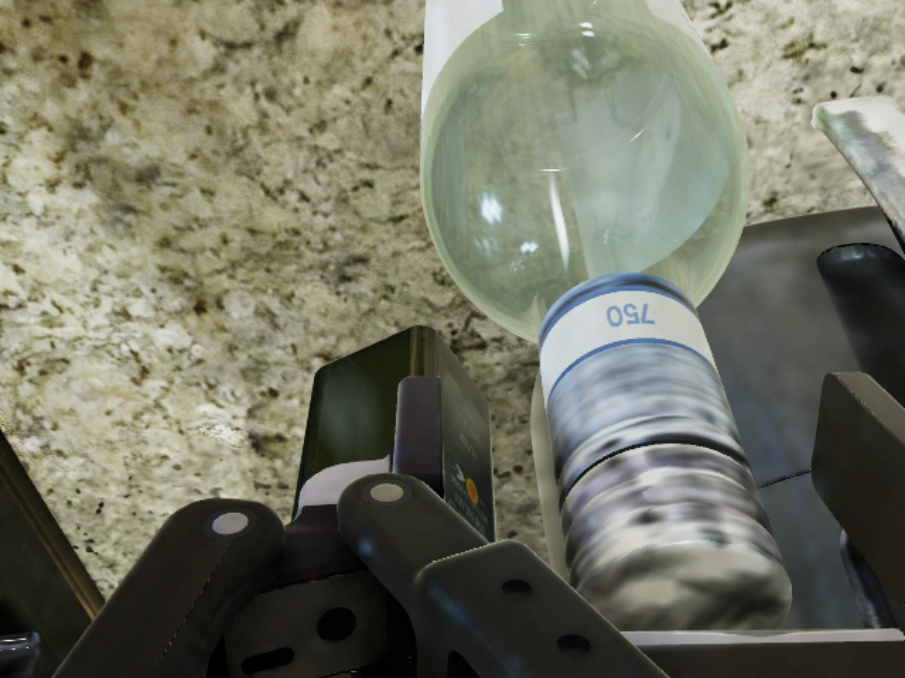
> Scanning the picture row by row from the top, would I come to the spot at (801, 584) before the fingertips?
no
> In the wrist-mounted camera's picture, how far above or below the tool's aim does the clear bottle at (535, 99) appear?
48 mm up
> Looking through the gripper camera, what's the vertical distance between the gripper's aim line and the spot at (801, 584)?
98 mm down
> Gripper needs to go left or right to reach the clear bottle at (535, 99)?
left
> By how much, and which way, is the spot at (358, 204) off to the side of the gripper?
69 mm to the left
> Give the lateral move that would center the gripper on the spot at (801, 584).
74 mm to the right
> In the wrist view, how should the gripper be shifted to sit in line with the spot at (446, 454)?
30 mm to the left, 128 mm down
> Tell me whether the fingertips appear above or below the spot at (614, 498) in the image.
above
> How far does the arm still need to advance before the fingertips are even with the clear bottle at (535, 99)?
42 mm
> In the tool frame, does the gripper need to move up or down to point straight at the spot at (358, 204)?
down
